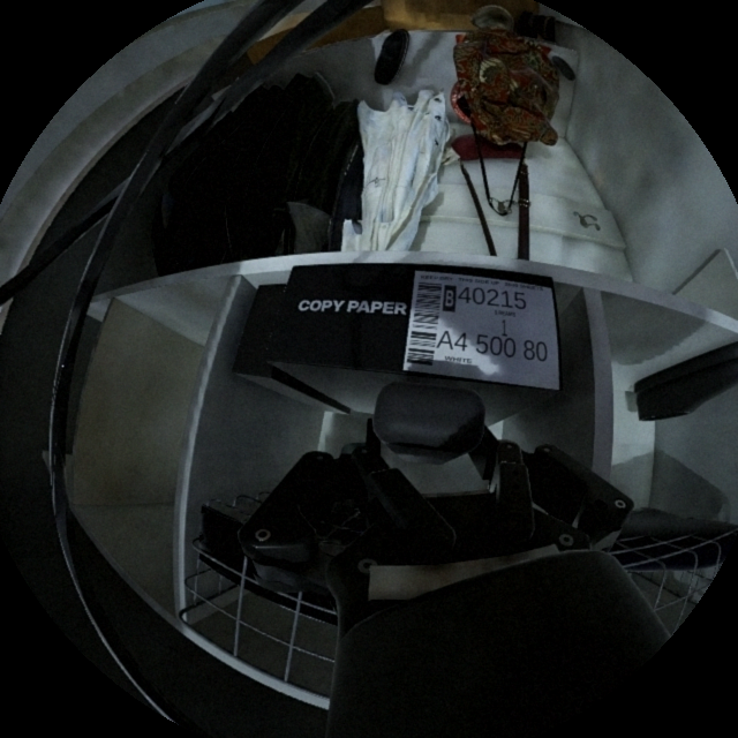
depth of the white jacket near (x=409, y=159)
[centimetres] Format: JSON -> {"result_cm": 46.9}
What depth does the camera see the copy paper box near (x=444, y=309) at? [centimetres] Format: JSON -> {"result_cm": 19.0}
Order the grey case near (x=445, y=436) and the spot at (x=275, y=403) by distance to the camera: which is closest? Format: JSON -> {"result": "grey case near (x=445, y=436)"}
Compared with the spot at (x=584, y=262), is the spot at (x=323, y=614) farther from the camera? Format: JSON -> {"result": false}
What is the Euclidean distance between the white jacket near (x=409, y=159) and the copy paper box near (x=444, y=309)? [centimetres] Format: JSON -> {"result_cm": 48.9}
Please tell me the depth of the spot at (x=206, y=264) as seen from the camera. [centimetres] Format: JSON -> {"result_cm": 60.2}
Depth estimate for the spot at (x=451, y=317), please. [centimetres] Format: JSON -> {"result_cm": 18.7}
Nearer to camera: the spot at (x=228, y=224), or the spot at (x=442, y=353)? Format: JSON -> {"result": "spot at (x=442, y=353)"}
